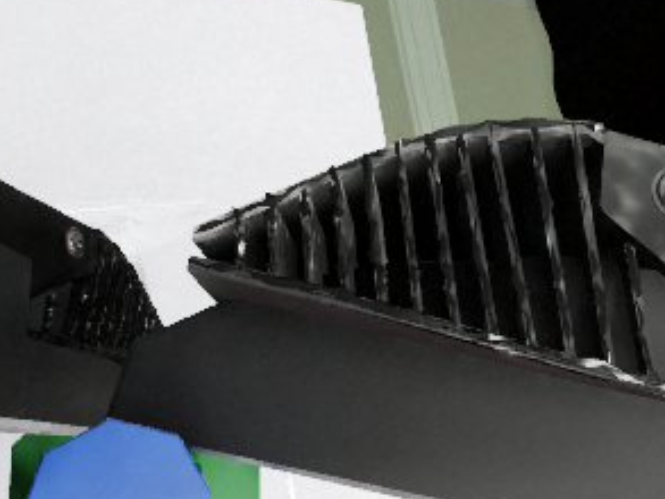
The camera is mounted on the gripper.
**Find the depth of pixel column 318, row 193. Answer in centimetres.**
8.2 cm

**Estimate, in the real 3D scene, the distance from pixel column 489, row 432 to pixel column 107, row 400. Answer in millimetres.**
113 mm

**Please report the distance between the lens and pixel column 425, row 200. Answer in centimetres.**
9.1 cm

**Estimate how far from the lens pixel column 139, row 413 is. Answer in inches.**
3.3 in

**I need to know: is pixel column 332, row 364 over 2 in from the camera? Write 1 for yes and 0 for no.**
1

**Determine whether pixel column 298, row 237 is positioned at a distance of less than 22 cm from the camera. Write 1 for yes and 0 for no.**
1

